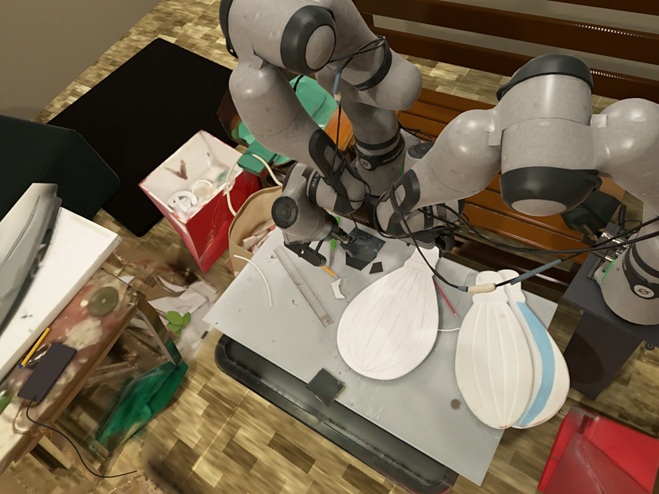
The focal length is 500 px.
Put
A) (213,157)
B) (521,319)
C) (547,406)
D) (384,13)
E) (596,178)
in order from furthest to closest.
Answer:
(213,157) → (384,13) → (521,319) → (547,406) → (596,178)

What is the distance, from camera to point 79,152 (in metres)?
2.227

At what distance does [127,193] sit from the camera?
244.3 cm

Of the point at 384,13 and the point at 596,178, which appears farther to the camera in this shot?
the point at 384,13

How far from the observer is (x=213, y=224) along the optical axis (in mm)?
1922

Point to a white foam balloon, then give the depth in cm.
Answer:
(493,388), 113.9 cm

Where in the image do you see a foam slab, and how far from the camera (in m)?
(20, 256), 1.615 m

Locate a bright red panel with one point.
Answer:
(623, 442)

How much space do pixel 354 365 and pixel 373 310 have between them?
156mm

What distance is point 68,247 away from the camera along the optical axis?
1636mm

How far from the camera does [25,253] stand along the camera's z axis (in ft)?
5.307

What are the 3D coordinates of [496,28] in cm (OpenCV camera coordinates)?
(54.8, -71.7, 165.2)

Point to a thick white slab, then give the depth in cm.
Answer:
(43, 296), 154.6 cm

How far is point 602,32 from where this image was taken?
58.11 inches

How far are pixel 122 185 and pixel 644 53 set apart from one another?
220.3 centimetres

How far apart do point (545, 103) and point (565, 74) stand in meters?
0.048

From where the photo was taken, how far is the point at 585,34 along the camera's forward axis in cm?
150.7

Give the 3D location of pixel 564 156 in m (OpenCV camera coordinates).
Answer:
(0.290, -0.112, 0.623)

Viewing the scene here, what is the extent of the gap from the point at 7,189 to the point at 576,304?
2127 millimetres

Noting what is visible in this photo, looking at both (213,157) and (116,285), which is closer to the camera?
(116,285)

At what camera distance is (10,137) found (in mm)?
2251
